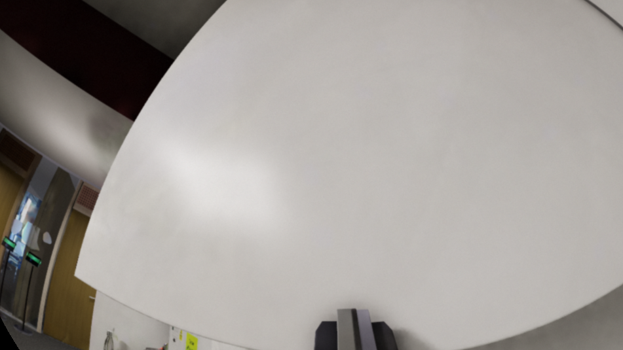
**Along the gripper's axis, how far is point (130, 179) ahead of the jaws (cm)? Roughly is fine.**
11 centimetres

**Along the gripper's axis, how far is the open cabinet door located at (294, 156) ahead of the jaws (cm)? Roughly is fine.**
7 centimetres

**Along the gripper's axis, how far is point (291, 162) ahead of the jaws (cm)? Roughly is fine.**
7 centimetres

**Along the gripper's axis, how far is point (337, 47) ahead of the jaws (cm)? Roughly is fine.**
14 centimetres

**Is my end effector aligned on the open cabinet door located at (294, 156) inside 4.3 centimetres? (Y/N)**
N

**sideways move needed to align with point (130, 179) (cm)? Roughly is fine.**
19 centimetres to the left

